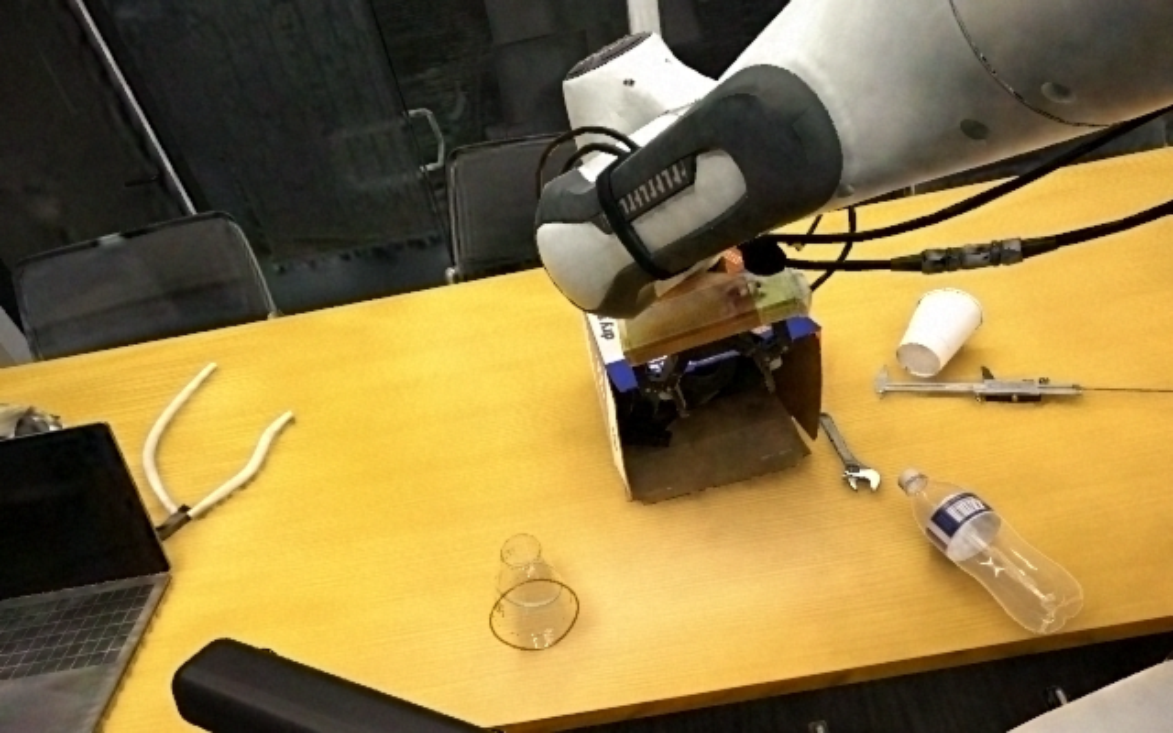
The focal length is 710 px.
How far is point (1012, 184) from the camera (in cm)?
29.7
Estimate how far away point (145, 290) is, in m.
1.568
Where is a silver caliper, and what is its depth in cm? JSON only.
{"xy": [1021, 391], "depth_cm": 89.2}
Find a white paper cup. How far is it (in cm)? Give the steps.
Location: (944, 319)
Endpoints: (900, 366), (967, 293)
Apparent size = sqrt((967 - 900)**2 + (366 - 293)**2) = 99 px
Actual size ~ 13.1 cm
Distance = focal length * actual size / apparent size = 710 * 13.1 / 99 = 93.9 cm
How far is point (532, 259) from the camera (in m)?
1.555
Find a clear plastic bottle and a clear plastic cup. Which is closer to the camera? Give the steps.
Clear plastic bottle: at (975, 534), depth ~ 68.7 cm
Clear plastic cup: at (537, 587), depth ~ 80.1 cm
Compare the depths: 68.7 < 80.1
Closer to the camera: clear plastic bottle
